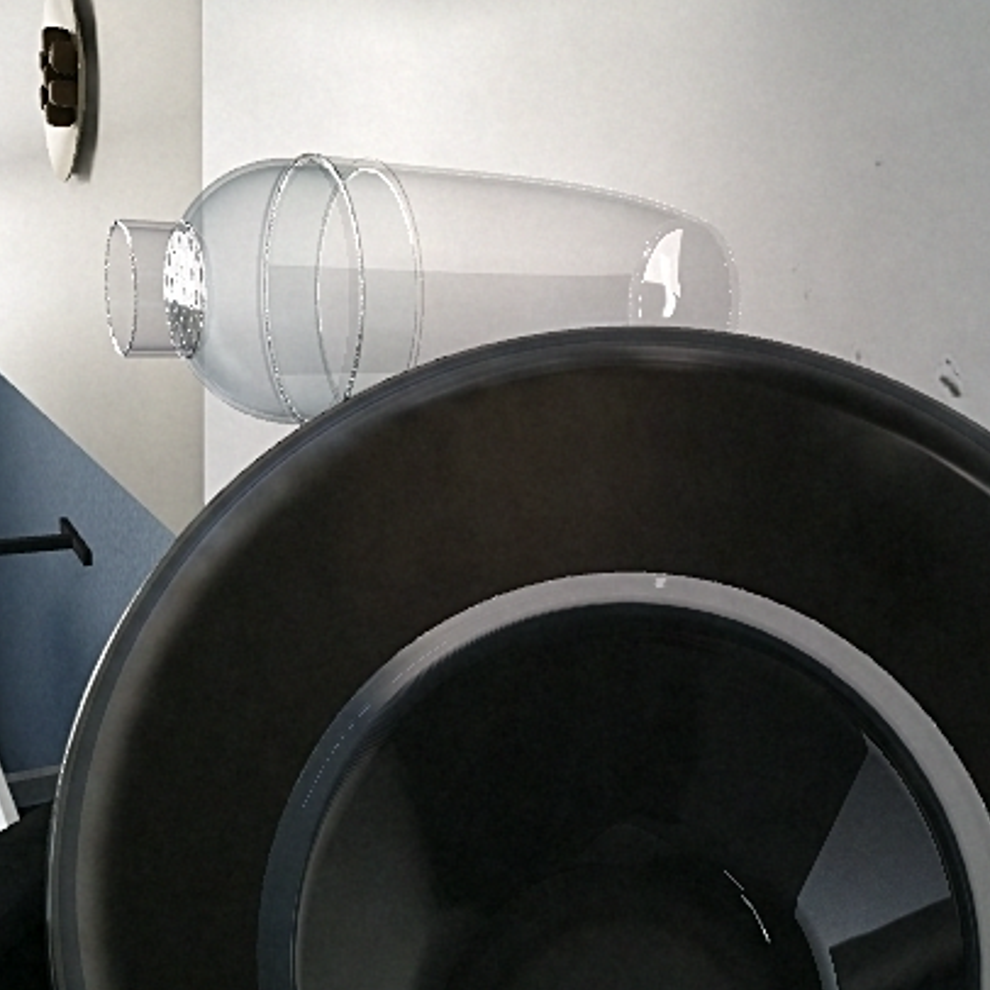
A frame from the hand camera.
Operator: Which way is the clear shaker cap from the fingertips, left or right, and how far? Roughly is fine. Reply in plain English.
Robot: Around 12cm to the left.
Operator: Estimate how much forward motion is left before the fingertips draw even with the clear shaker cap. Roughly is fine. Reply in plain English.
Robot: Around 22cm to go.
